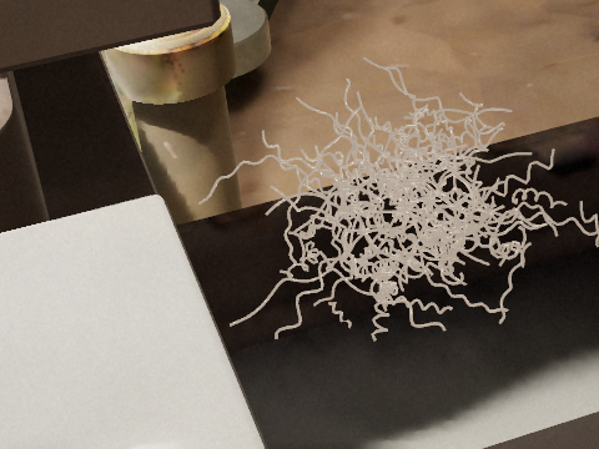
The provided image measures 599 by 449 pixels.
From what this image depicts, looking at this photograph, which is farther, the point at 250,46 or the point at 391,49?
the point at 391,49

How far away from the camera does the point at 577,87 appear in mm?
1702

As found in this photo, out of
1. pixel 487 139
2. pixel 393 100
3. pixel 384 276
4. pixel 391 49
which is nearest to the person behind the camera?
pixel 384 276

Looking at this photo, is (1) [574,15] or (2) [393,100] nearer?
(2) [393,100]

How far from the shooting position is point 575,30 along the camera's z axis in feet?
6.082

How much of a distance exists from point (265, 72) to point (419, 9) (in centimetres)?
33.2

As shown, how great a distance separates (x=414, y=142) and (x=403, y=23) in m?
0.392

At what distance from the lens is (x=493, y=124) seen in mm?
1639

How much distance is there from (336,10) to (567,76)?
1.529 feet

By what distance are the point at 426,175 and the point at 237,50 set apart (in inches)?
55.63

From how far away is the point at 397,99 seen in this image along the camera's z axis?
67.83 inches

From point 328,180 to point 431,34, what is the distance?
0.460 metres

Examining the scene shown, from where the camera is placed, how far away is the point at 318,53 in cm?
187.0

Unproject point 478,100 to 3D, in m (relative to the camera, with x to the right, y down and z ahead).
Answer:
(0.274, -0.190, 1.698)

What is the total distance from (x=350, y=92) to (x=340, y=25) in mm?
241

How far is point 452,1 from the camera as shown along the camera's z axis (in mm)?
1983

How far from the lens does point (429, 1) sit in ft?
6.534

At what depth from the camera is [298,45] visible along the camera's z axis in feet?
6.230

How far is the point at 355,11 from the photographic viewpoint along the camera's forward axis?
78.17 inches

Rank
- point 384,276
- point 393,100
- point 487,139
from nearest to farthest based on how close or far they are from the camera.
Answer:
point 384,276 → point 487,139 → point 393,100

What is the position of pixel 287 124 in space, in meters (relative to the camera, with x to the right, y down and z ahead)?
(-0.018, -0.153, 1.691)

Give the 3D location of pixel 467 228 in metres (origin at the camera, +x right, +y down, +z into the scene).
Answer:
(0.041, 0.001, 0.272)
